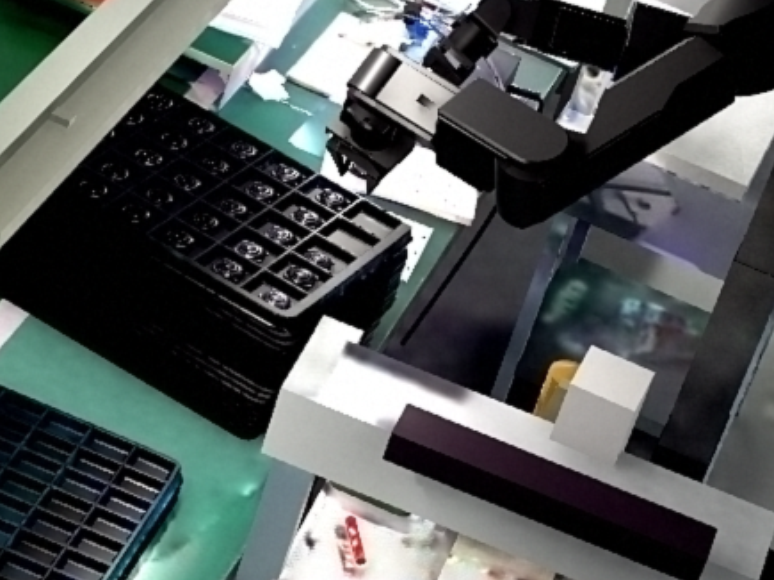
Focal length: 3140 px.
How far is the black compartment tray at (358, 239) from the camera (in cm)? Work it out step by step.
Real size ≈ 39.1 cm
Opposite edges: (110, 144), (355, 284)
Size in the image = √((355 - 110)² + (284 - 144)²) = 282 px
Distance = focal length · real size / size in the image = 3140 · 39.1 / 282 = 435.4 cm
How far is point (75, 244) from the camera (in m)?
4.053
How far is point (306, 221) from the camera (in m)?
4.149
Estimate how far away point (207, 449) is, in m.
4.008
